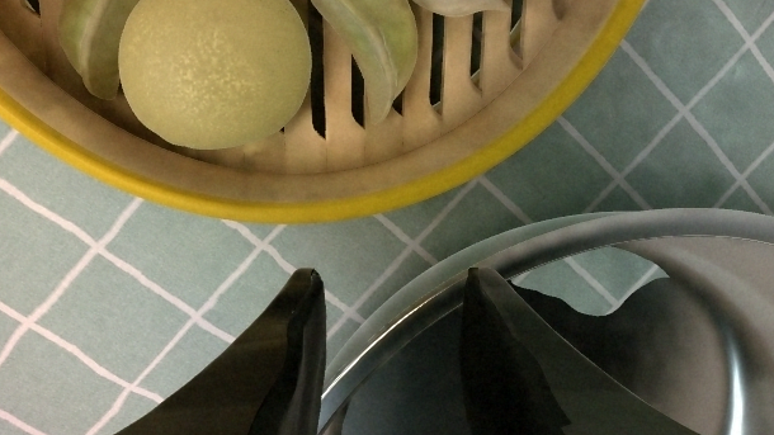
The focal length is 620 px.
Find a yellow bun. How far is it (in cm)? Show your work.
Location: (207, 67)
Edge pixels: (120, 77), (308, 39)
Span in the image = sqrt((308 - 120)^2 + (77 - 39)^2) = 192 px
True span: about 5.1 cm
Depth = focal length * true span / span in the image = 620 * 5.1 / 192 = 16.5 cm
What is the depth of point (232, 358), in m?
0.081
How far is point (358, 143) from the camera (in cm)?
21.3
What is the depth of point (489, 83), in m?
0.216
